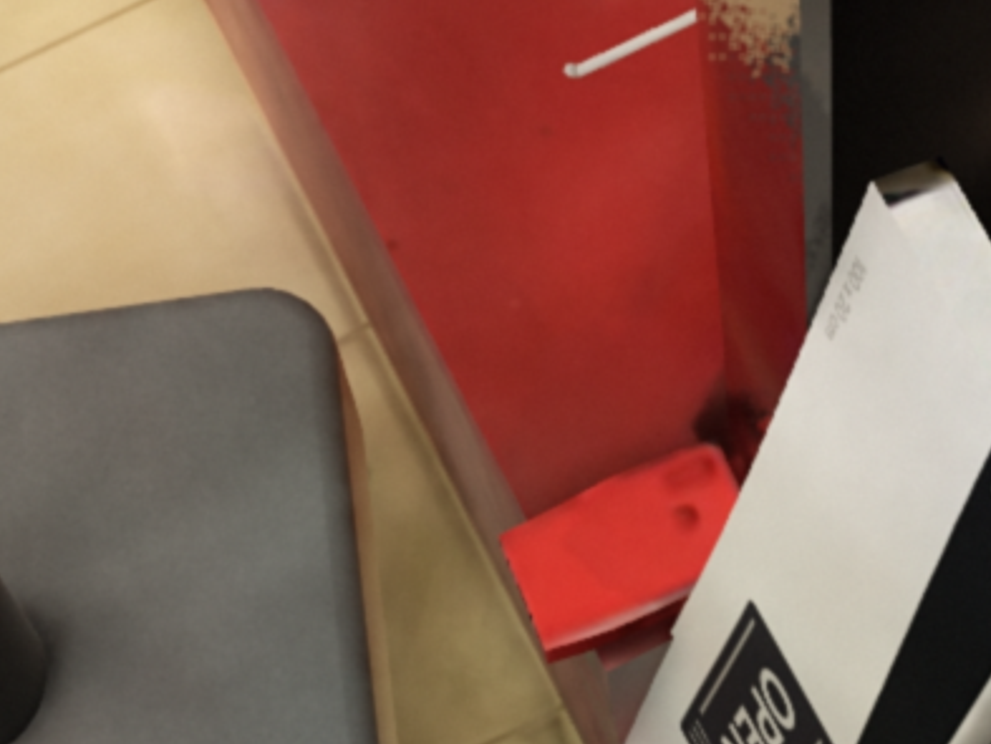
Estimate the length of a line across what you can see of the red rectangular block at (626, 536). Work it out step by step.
Physical size ≈ 9.9 cm
Edges: (602, 482), (663, 619)
Size in pixels = √((663 − 602)² + (619 − 482)²) = 150 px
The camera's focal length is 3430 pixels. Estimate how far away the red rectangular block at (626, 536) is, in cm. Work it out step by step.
Distance = focal length × physical size / size in pixels = 3430 × 9.9 / 150 = 226.4 cm
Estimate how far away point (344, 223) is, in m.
2.645
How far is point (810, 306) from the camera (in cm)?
187.5
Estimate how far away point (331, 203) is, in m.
2.673
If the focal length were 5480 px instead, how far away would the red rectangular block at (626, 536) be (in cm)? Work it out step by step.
Distance = focal length × physical size / size in pixels = 5480 × 9.9 / 150 = 361.7 cm
